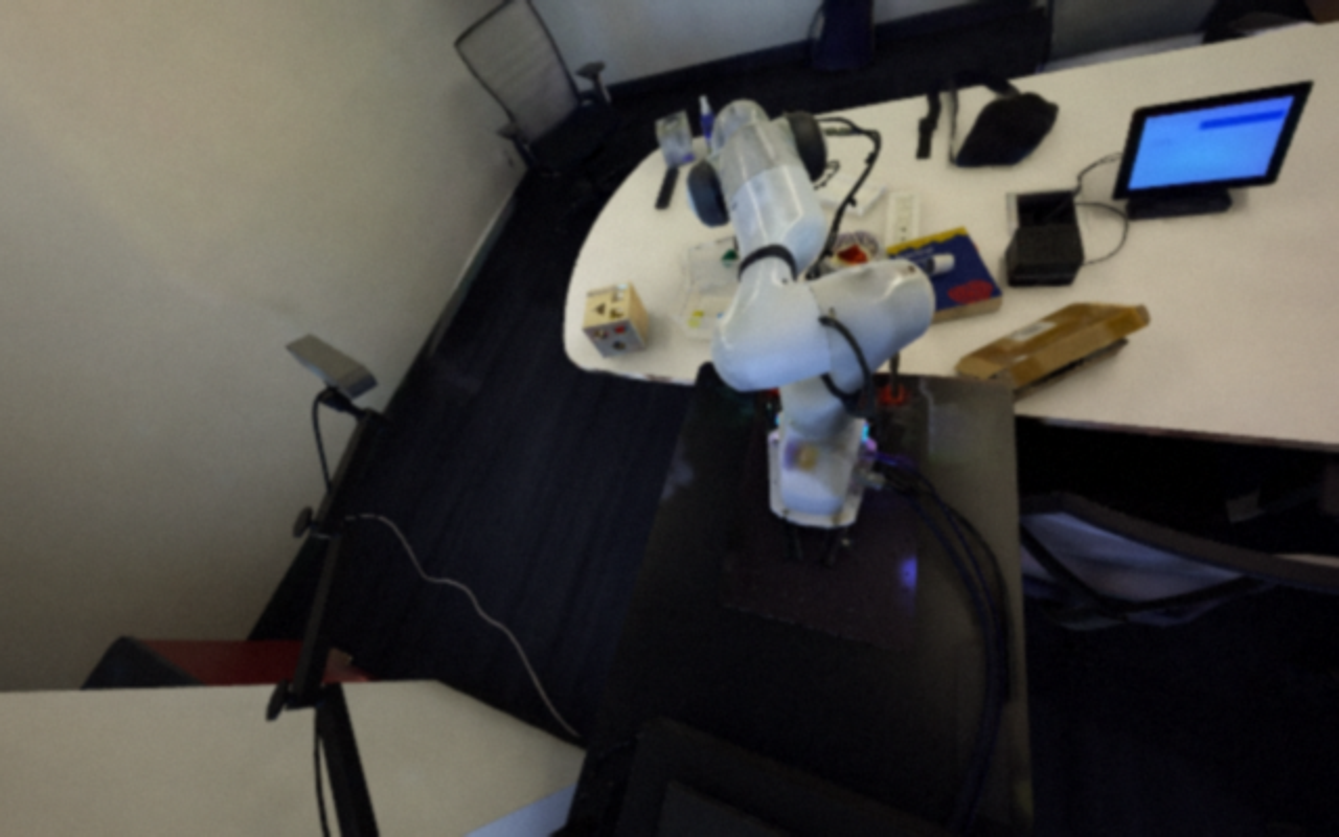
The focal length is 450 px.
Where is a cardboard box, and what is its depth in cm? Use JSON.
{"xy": [1097, 321], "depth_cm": 84.6}
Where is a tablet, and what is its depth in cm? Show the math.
Position in the image: (1220, 128)
Edge pixels: (1205, 96), (1224, 213)
Span in pixels = √((1224 - 1205)² + (213 - 96)²) = 119 px
Physical span ≈ 24.6 cm
Depth = focal length × physical span / span in pixels = 450 × 24.6 / 119 = 93.0 cm
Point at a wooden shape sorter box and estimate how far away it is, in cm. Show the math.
Position in the image: (639, 327)
Edge pixels: (608, 287), (621, 353)
Span in pixels = √((621 - 608)² + (353 - 287)²) = 67 px
Physical span ≈ 19.2 cm
Depth = focal length × physical span / span in pixels = 450 × 19.2 / 67 = 129.0 cm
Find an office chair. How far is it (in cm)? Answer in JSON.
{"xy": [570, 128], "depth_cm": 255.9}
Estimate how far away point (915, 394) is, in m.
0.84
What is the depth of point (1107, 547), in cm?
84.9
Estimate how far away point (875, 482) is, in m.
0.71
